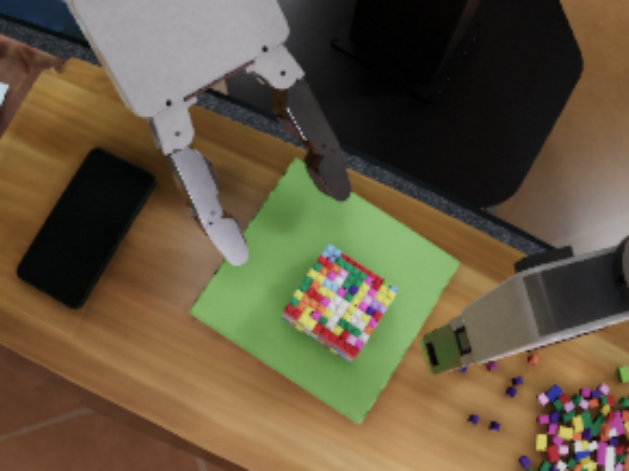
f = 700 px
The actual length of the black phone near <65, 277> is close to sixteen centimetres.
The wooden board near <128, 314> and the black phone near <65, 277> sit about eight centimetres from each other.
